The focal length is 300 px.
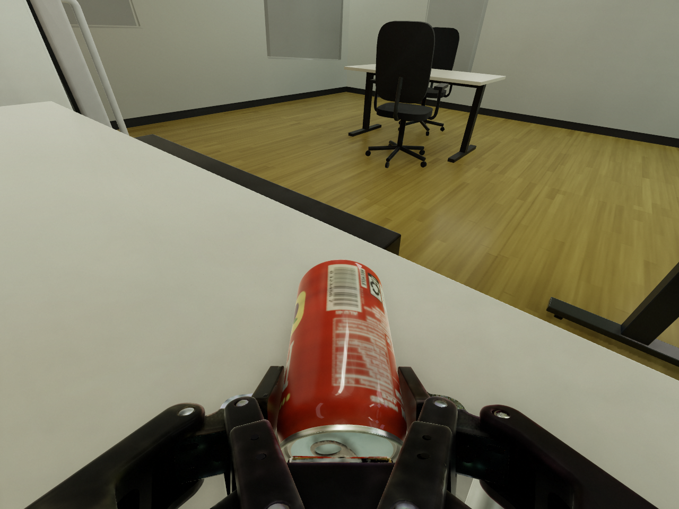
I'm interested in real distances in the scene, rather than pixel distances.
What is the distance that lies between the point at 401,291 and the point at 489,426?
0.489 feet

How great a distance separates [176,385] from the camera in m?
0.175

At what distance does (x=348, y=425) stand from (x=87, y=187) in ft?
1.467

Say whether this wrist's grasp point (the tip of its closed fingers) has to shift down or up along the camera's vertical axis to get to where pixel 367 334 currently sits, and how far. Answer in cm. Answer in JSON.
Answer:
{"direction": "up", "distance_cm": 2.9}

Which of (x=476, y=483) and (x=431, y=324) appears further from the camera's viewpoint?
(x=431, y=324)

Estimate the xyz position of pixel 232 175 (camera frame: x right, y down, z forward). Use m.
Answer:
(-0.171, -0.126, 0.473)

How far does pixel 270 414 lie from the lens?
0.122 meters

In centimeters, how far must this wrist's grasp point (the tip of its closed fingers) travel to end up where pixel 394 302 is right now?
9.2

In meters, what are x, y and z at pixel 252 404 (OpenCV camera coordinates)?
(-0.031, 0.054, 0.107)

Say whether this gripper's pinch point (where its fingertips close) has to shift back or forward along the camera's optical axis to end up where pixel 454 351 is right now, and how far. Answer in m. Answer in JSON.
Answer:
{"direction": "forward", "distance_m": 0.041}

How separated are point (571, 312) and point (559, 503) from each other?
1.606 m

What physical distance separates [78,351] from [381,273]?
221 millimetres

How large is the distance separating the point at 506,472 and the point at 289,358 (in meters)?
0.094

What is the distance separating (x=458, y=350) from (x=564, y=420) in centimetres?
6.3

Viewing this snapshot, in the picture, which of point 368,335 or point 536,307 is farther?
point 536,307

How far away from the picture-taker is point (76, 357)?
18.7 cm

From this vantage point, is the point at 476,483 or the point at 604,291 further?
the point at 604,291

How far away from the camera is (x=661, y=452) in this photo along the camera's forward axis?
0.507ft

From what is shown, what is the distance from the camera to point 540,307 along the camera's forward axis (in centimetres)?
144.0

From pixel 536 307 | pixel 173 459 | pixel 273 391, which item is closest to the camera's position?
pixel 173 459

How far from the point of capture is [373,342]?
0.138 m

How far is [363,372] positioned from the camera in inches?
4.84

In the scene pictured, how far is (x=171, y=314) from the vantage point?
0.713ft

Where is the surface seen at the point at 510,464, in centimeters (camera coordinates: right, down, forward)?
(5.6, 6.9, 9.7)

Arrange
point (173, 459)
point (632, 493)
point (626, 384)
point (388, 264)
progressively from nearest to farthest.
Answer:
point (632, 493), point (173, 459), point (626, 384), point (388, 264)

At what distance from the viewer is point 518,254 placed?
1784 millimetres

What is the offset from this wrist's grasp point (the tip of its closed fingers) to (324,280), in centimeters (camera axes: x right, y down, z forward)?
(-0.9, -5.3, 1.1)
